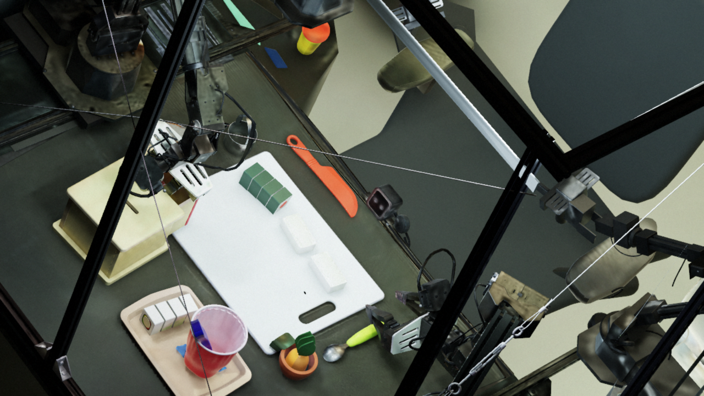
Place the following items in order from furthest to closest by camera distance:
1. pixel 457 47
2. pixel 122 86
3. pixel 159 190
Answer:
1. pixel 122 86
2. pixel 159 190
3. pixel 457 47

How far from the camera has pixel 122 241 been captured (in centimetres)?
412.7

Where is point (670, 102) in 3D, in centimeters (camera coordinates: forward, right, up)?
(302.4, 39.5, 11.9)

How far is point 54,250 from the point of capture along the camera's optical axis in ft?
13.818

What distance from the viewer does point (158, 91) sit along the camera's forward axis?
3.497m

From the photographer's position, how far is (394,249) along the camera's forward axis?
14.599ft

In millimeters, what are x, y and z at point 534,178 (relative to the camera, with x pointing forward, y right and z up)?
(2978, 223, 24)

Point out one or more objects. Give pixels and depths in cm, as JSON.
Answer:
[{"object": "rice block", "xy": [323, 274], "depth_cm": 432.4}, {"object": "red knife", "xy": [331, 178], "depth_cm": 450.0}, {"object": "green sushi slice", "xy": [268, 189], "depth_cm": 438.2}, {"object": "green handled spoon", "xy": [363, 334], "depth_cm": 428.6}, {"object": "white sushi roll", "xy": [154, 319], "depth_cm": 414.0}]

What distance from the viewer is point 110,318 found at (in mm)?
4163

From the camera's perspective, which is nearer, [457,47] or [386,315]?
[457,47]

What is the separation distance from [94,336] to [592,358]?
3.003 feet

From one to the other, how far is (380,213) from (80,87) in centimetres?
59.3

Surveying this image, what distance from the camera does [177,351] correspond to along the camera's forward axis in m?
4.161

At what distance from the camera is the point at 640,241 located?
4.261 m

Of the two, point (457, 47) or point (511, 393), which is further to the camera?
point (511, 393)

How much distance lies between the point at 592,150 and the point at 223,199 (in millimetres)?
1546

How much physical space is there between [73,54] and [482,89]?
1570 mm

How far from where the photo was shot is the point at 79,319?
3.950 m
